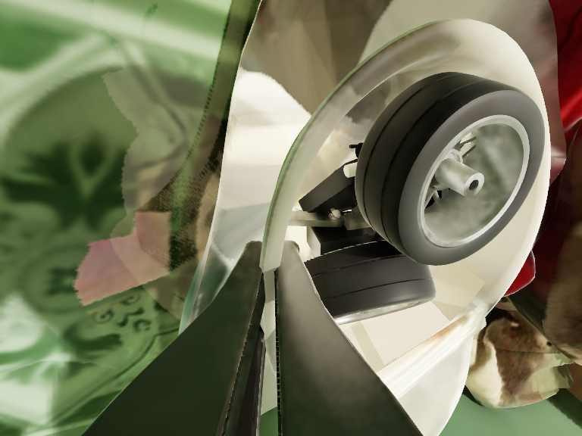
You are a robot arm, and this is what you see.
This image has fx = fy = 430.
i need the depth for the wheel located at x=406, y=134
[millimetres]
=> About 98 millimetres from the camera.
Tell me how far it is between the surface at x=166, y=306 and the surface at x=90, y=139. [millimetres]
=> That's roughly 106 millimetres.
Depth of the surface at x=61, y=377 from the viewer? [millimetres]
=> The surface at x=61, y=377 sits about 224 millimetres away.
how far away is the wheel located at x=406, y=134 from the surface at x=336, y=35
[millimetres]
=> They're about 109 millimetres apart.
Relative to the camera, is the surface at x=166, y=306 nearer than the surface at x=523, y=425? Yes or no?
=> yes
